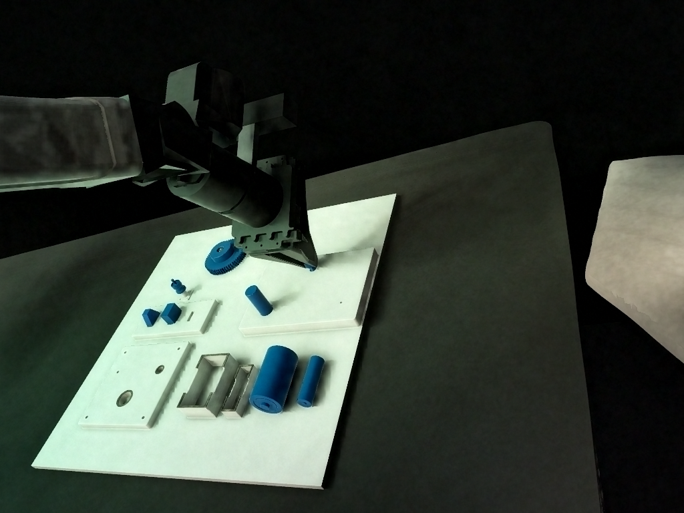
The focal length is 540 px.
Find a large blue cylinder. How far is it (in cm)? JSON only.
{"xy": [269, 381], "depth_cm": 51.6}
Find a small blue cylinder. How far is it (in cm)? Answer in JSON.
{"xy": [254, 294], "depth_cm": 59.7}
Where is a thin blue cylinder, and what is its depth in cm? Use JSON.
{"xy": [308, 390], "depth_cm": 51.3}
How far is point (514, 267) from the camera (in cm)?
54.3
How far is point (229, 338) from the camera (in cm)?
63.6
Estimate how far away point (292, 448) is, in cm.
49.0
